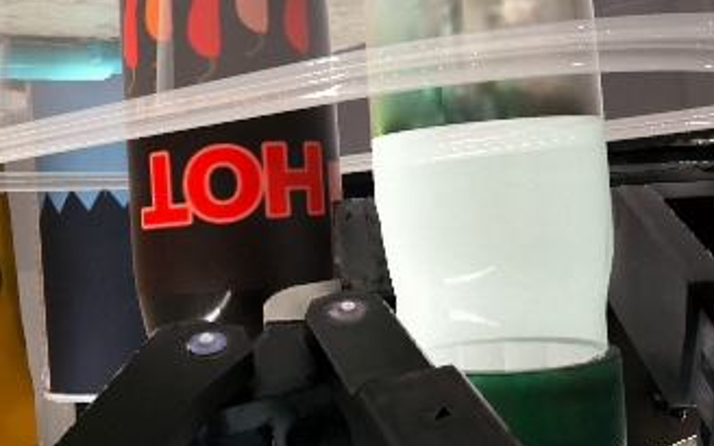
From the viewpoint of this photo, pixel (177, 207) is 190 millimetres away.
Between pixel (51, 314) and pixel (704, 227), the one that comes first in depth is pixel (51, 314).
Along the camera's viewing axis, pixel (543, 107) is 154 millimetres out.
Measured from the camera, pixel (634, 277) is 157 millimetres away.
